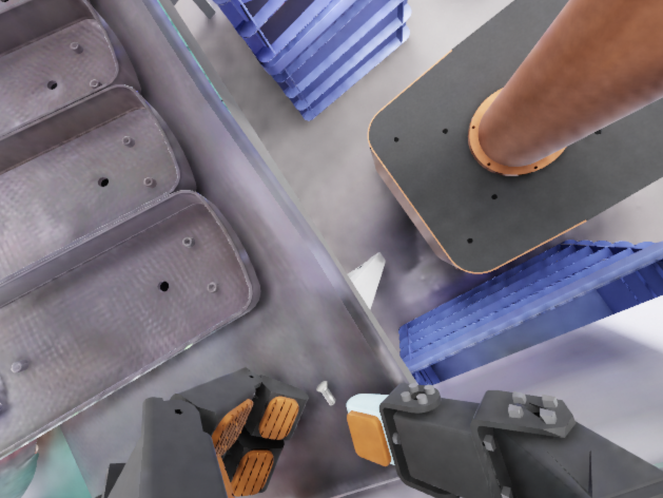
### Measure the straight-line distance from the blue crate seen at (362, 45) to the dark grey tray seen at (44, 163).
roughly 89.0 centimetres

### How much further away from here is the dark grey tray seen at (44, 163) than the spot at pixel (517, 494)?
6.7 centimetres.

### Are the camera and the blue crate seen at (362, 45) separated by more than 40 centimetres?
Yes

